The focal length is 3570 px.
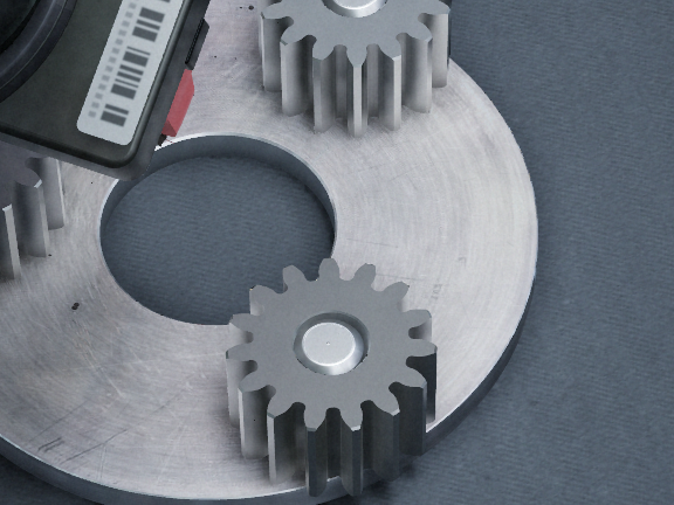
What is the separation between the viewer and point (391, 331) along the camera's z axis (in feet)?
2.351

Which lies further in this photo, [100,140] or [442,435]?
[442,435]

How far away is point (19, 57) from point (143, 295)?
0.481ft

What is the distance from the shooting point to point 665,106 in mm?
792

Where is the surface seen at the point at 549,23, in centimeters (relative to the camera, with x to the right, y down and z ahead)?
(4.8, -5.2, 80.7)

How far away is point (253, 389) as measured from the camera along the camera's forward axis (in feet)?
2.325

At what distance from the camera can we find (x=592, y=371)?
75.1cm

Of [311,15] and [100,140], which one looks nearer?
[100,140]

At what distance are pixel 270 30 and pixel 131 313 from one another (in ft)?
0.228

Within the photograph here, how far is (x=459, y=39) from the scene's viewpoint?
2.638ft

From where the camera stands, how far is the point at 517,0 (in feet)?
2.660

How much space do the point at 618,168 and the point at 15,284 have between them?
135 millimetres

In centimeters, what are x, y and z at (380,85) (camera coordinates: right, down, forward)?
(0.9, -3.6, 77.0)

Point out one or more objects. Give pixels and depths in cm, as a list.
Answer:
- silver gear [348, 67]: 76.1 cm

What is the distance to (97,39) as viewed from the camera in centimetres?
62.6

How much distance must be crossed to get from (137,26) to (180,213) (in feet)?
0.508

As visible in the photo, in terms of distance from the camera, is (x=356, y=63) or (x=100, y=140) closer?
(x=100, y=140)

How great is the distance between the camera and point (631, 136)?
787 mm
